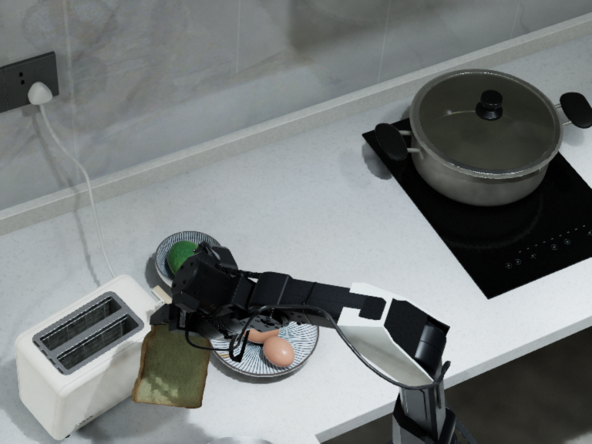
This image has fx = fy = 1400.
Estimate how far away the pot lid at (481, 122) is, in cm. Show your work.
Real size: about 26.0 cm
Opposite edges: (414, 122), (559, 122)
Size in the image = 559 - 414 = 145 px
Distance from the camera = focal length * real size / size in the image = 1400 * 26.0 / 145 = 251.0 cm
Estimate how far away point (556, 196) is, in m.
2.505
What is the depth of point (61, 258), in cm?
234.9
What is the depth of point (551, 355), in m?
3.339
